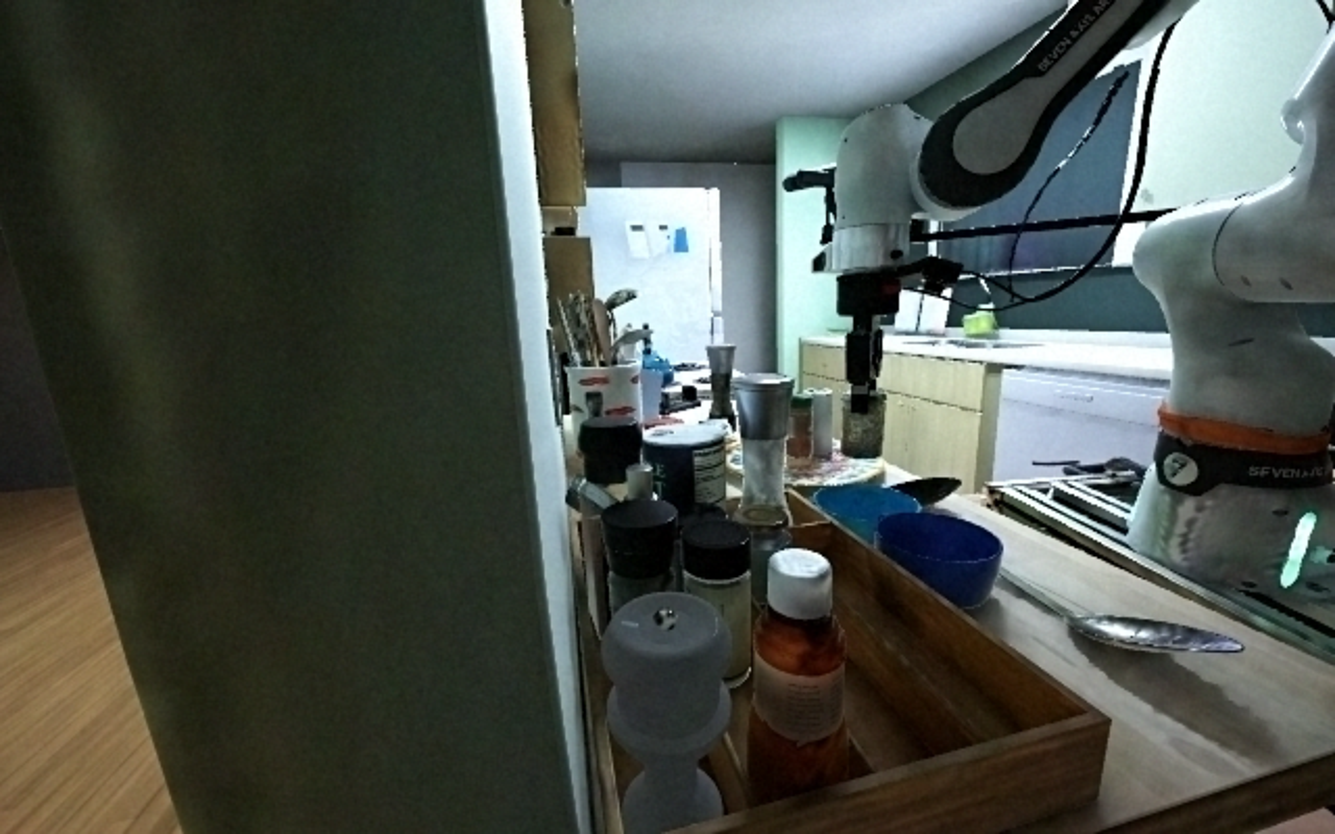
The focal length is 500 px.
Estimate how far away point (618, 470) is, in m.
0.384
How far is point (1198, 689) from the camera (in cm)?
34.5
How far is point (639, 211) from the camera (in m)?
2.276
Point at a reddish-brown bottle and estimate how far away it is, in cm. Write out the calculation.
Location: (791, 728)
Edges: (797, 619), (797, 794)
Size in the image = 794 - 619 = 175 px
Real size ≈ 8.4 cm
Distance = focal length · real size / size in the image = 500 · 8.4 / 175 = 24.0 cm
